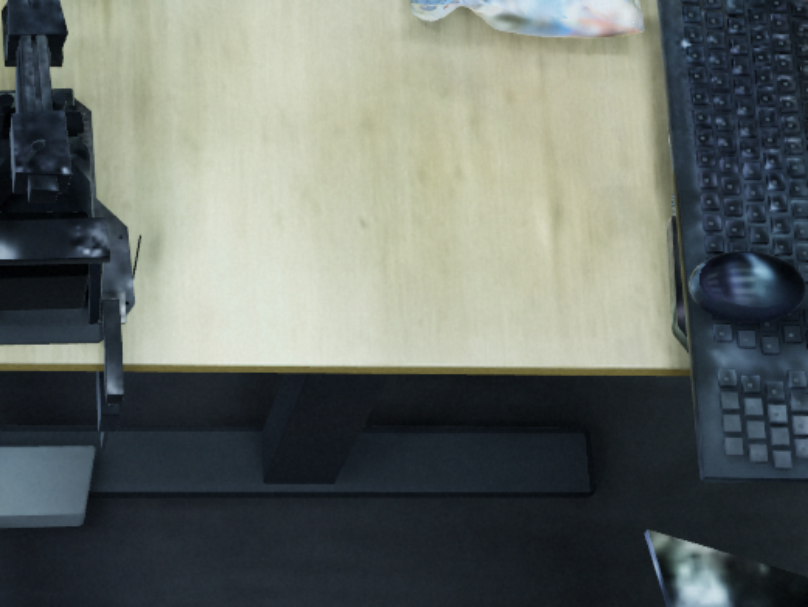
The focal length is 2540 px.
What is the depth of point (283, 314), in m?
2.090
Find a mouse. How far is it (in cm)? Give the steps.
Position in the image: (749, 281)
Edges: (747, 251), (747, 322)
Span in the image = 322 - 251 = 71 px
Real span ~ 5.7 cm
Distance = focal length * real span / span in the image = 2540 * 5.7 / 71 = 203.9 cm
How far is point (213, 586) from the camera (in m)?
2.763
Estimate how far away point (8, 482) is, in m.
2.731
